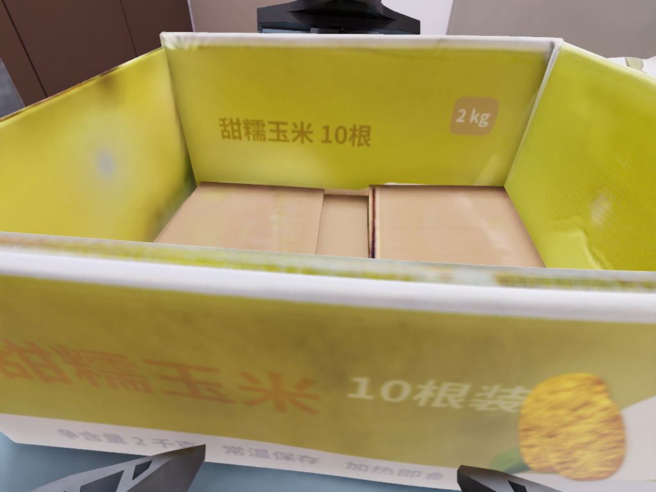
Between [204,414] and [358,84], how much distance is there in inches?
9.92

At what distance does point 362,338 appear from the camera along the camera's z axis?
0.266ft

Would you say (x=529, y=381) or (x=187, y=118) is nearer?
(x=529, y=381)

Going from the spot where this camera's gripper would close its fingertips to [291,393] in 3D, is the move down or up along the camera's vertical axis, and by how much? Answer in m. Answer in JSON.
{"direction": "up", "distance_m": 0.029}

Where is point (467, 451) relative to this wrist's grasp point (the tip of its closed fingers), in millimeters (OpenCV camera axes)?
(49, -2, 13)

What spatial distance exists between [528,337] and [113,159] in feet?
0.797

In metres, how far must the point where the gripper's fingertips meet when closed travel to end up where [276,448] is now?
0.038

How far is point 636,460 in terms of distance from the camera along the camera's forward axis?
0.119m

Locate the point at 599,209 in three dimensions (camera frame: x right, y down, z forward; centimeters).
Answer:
(15.3, -2.0, 19.5)

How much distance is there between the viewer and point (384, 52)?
0.262m

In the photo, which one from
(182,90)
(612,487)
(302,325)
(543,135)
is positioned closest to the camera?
(302,325)

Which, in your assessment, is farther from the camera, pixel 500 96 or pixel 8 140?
pixel 500 96

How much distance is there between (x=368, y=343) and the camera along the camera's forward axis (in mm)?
82

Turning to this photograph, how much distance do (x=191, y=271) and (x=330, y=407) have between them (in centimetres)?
6.4

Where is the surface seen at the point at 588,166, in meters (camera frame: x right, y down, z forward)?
(0.156, -0.047, 0.206)

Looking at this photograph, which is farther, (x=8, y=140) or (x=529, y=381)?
(x=8, y=140)

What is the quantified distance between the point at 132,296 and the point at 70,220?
0.146m

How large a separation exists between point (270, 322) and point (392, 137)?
25.3 cm

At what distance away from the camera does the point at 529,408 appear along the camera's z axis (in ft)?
0.320

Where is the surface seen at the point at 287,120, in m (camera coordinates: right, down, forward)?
(-0.034, -0.107, 0.295)

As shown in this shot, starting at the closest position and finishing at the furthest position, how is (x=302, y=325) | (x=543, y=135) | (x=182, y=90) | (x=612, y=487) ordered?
1. (x=302, y=325)
2. (x=612, y=487)
3. (x=543, y=135)
4. (x=182, y=90)

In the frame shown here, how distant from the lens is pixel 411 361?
8.6cm

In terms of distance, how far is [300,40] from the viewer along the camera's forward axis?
0.261 metres

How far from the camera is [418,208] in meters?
0.296

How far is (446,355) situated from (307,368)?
0.036 meters

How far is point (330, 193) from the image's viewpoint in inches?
13.22

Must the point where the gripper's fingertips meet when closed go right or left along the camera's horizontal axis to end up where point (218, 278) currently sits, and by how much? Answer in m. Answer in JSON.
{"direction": "left", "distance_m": 0.022}
